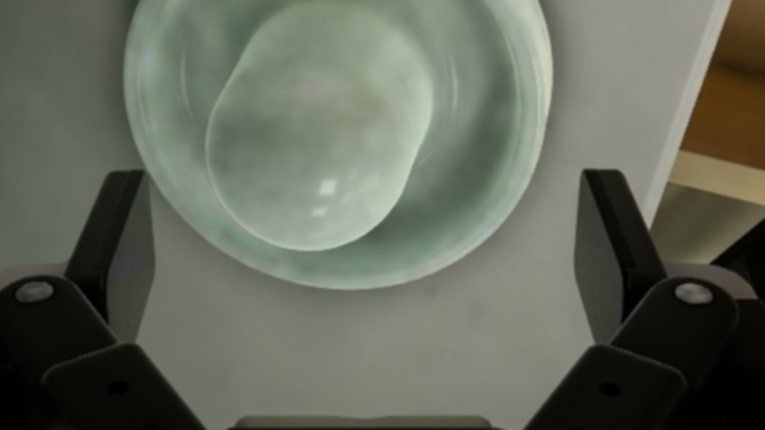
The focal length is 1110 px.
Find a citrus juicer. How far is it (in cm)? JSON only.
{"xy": [426, 73], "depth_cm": 25.3}
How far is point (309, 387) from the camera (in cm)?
31.5
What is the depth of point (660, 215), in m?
1.23
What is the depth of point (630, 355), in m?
0.13
